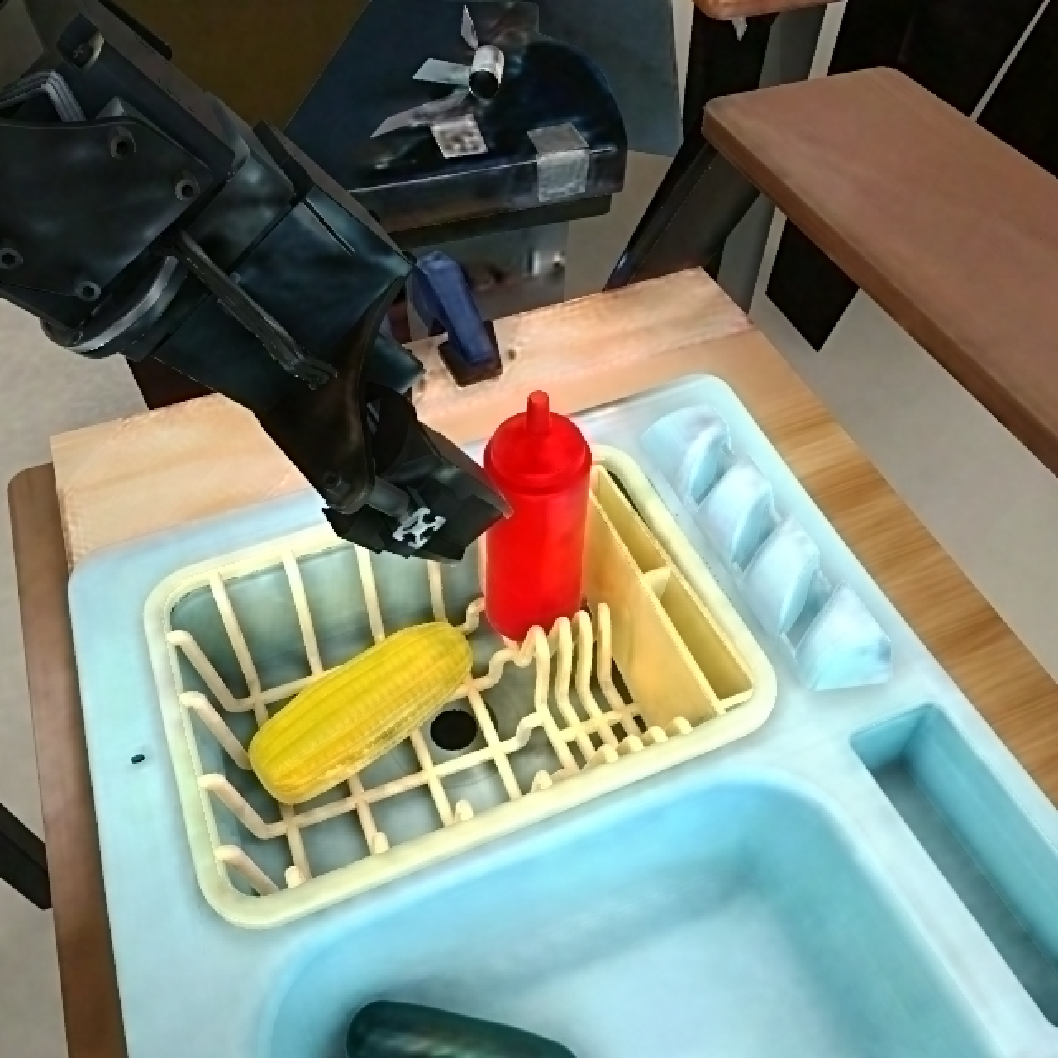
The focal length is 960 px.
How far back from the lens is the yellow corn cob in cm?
Approx. 31.3 centimetres.
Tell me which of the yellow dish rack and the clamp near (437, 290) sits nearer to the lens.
The yellow dish rack.
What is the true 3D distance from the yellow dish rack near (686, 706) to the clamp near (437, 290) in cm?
Approx. 28.7 centimetres.
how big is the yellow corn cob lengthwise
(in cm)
Approx. 8.4 centimetres.
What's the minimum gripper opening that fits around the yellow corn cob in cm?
Approx. 3.4 centimetres.
